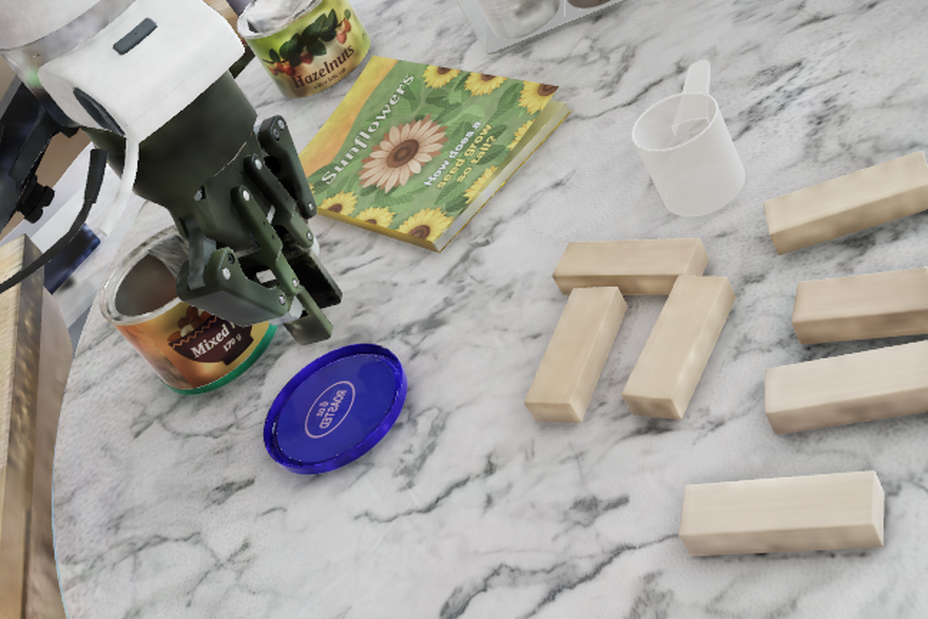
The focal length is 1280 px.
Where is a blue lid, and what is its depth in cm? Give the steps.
Pixel: (321, 409)
Edge pixels: (280, 465), (392, 352)
Size in the image = sqrt((392 - 280)^2 + (465 - 352)^2) = 159 px
Real size: about 8.7 cm
Distance from the camera = focal length * real size / size in the image = 1280 * 8.7 / 159 = 70.0 cm
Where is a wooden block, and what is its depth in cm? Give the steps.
Pixel: (854, 399)
Edge pixels: (842, 355), (853, 422)
Size in the image = sqrt((853 - 842)^2 + (422 - 355)^2) = 68 px
Real size: about 2.9 cm
Distance from the camera = focal length * real size / size in the image = 1280 * 2.9 / 68 = 54.6 cm
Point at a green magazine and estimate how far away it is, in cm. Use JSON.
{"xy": [444, 148], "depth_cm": 80.6}
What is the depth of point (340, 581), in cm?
60.5
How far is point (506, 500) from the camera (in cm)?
58.9
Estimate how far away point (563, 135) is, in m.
0.78
